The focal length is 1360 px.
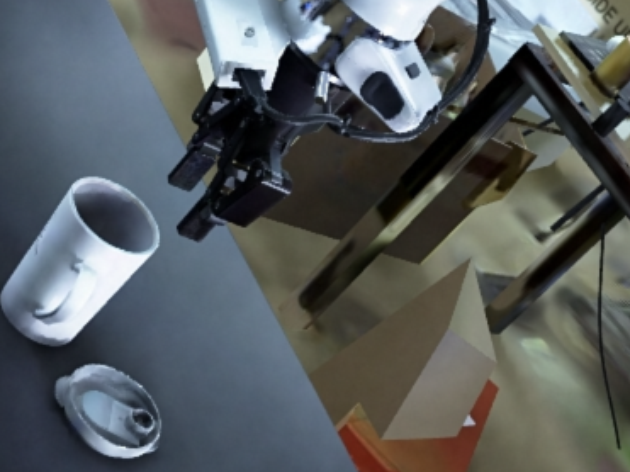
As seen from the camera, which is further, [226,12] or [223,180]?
[223,180]

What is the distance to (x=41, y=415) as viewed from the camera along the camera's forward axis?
108.0 centimetres

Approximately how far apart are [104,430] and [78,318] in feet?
0.313

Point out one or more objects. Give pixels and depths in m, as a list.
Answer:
- lid (129, 415): 1.117 m
- white mug (48, 284): 1.099 m

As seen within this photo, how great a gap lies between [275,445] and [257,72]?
0.485m

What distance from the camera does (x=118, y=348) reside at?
119.8 centimetres

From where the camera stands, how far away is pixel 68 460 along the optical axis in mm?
1064

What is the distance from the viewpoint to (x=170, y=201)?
1.420 m

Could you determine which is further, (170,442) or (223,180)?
(170,442)

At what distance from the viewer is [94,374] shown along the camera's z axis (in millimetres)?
1139

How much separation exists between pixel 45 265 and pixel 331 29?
34.2 cm

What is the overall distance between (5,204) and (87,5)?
1.434 feet

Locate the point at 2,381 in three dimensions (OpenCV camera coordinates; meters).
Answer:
(-0.247, 0.115, 1.078)

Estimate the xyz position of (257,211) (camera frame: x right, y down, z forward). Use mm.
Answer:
(-41, -17, 964)

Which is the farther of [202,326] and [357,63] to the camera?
[202,326]

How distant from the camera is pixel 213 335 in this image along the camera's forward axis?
1303mm

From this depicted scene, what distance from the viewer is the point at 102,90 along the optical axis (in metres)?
1.487

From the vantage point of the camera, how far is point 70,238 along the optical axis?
1076mm
